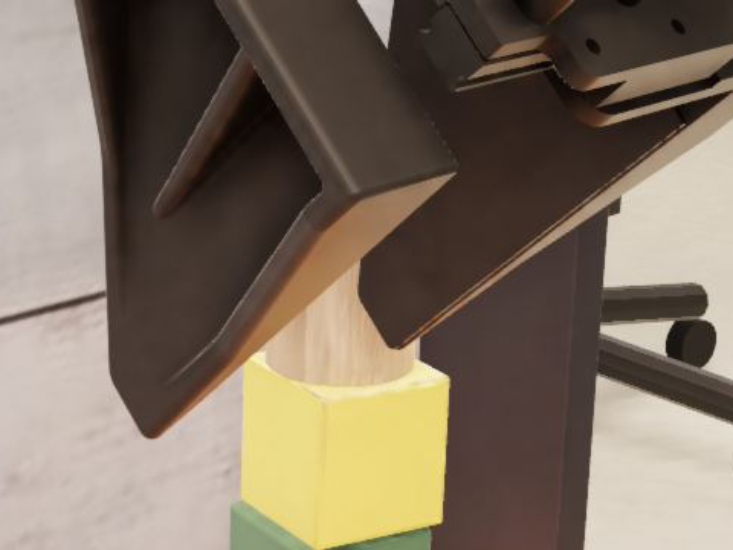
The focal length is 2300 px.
### Work out how far point (176, 292) is from the camera's viewpoint. (in mm)
325

### Camera-to-yellow cube at pixel (388, 472) range? (in mm)
425

### Point (301, 64) is how far from the camera? (in mm)
280

### Can you estimate how far point (121, 51) is from the yellow cube at pixel (388, 472)? (in mm)
132

### Depth of point (260, 31) from the viewer? (in mm)
279

### closer to camera: point (512, 155) or point (342, 93)?
point (342, 93)

### From the camera, how far is point (121, 51)? (in mm)
318

